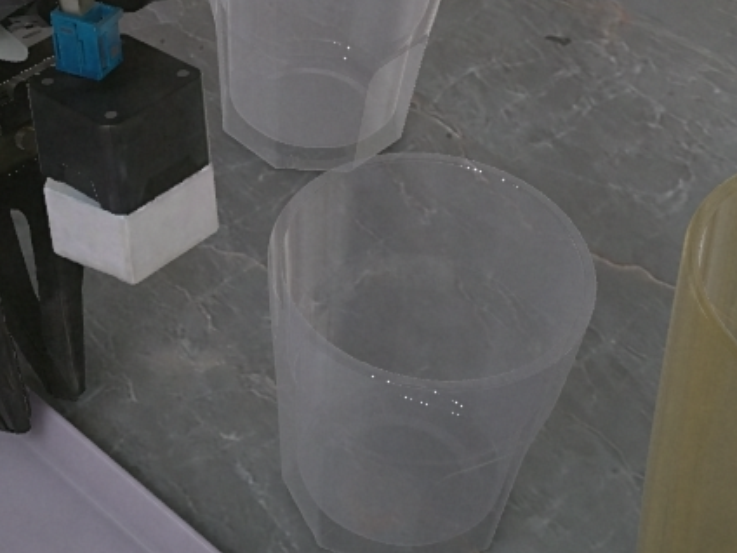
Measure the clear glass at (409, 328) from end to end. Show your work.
Real span ≈ 11.3 cm
Edges: (322, 547), (476, 162)
Span in the image = √((476 − 322)² + (547 − 162)²) = 415 px
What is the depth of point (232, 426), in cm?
54.8
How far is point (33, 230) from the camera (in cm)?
50.8
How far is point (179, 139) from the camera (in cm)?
42.9
